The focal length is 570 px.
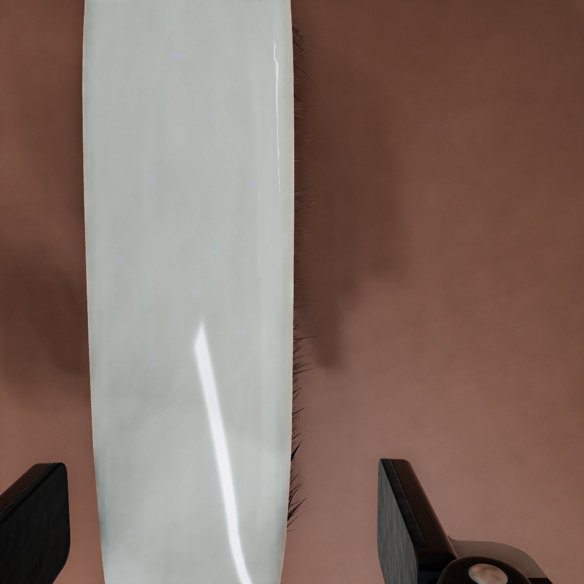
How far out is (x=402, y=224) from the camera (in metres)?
0.16

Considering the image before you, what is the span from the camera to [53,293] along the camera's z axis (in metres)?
0.16

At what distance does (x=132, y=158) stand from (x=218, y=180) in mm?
16

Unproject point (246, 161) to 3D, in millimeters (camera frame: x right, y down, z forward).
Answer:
(-8, -23, 100)

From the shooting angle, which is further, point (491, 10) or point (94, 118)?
point (491, 10)

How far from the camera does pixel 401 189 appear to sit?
0.510 feet

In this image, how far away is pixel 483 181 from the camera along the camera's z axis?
156 mm

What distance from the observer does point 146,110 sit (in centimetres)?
9.8

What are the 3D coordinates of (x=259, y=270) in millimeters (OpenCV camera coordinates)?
(-6, -4, 102)

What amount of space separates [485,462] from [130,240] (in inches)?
4.83

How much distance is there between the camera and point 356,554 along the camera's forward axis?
169 millimetres

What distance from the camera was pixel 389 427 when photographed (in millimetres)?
164

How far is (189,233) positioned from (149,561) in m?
0.06

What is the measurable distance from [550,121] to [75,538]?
0.588ft

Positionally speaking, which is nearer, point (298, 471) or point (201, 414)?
point (201, 414)

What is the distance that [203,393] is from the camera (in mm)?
103
